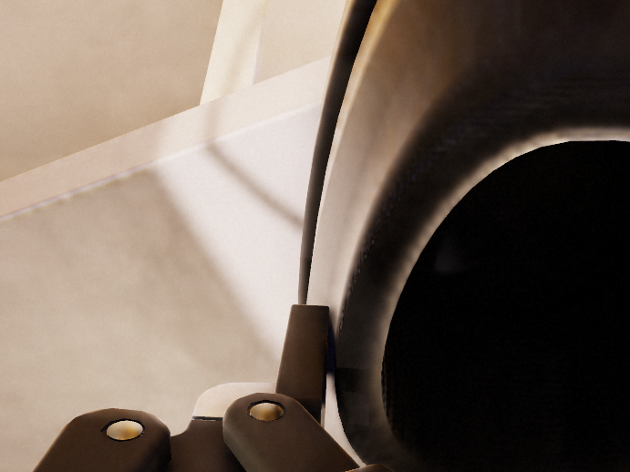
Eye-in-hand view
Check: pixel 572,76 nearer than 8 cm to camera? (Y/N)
N
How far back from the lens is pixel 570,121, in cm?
9.8
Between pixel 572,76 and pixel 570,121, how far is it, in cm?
0.5
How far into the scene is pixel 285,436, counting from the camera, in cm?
11.3
